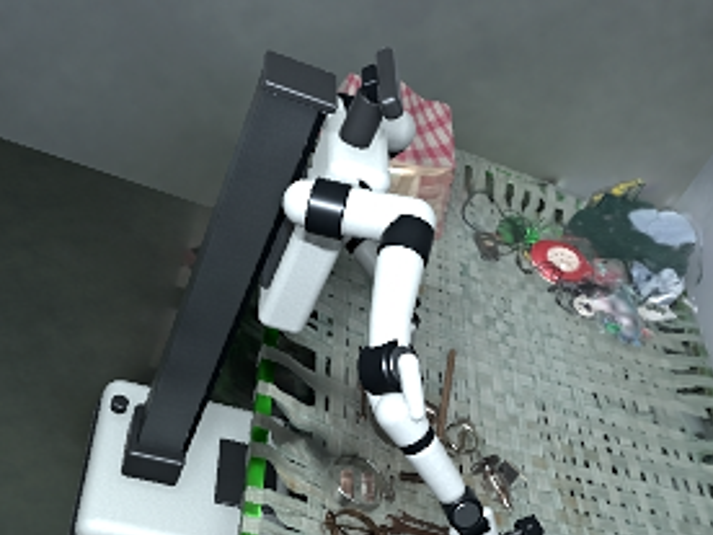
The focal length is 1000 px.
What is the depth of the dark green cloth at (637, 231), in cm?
320.0
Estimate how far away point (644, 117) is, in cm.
319.0
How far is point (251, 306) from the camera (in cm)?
313.3
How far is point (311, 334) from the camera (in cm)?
233.7
